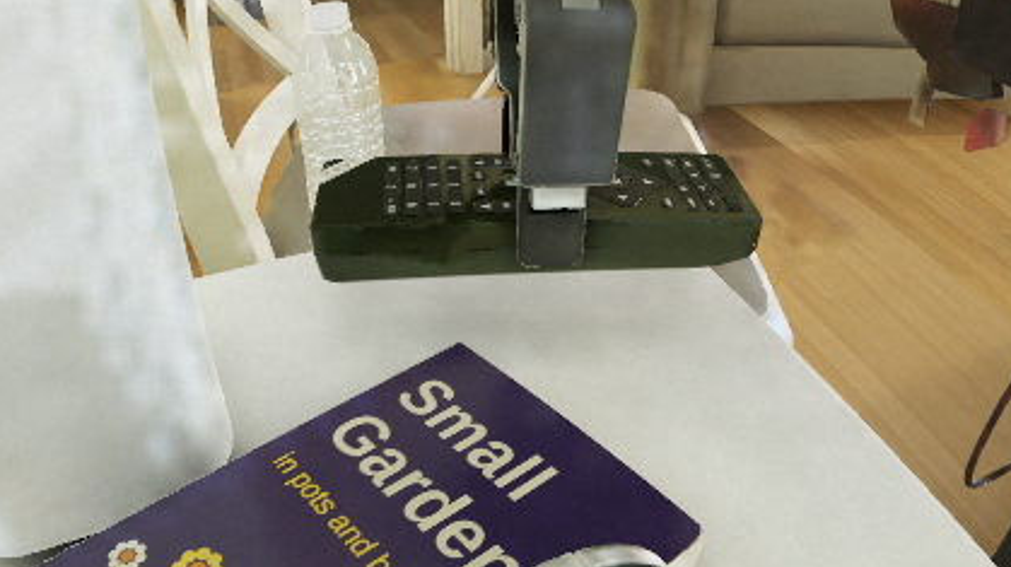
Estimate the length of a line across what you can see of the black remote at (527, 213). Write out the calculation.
Actual size ≈ 15.9 cm
Edge pixels: (308, 222), (754, 204)
Size in pixels = √((754 - 308)² + (222 - 204)²) = 446 px
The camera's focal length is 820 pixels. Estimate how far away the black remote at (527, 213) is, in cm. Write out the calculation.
Distance from the camera = focal length · actual size / size in pixels = 820 · 15.9 / 446 = 29.2 cm
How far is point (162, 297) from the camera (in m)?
0.197
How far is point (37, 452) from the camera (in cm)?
19.9
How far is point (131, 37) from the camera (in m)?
0.158
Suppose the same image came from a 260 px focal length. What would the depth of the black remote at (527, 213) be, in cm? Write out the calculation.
Distance from the camera = focal length · actual size / size in pixels = 260 · 15.9 / 446 = 9.3 cm
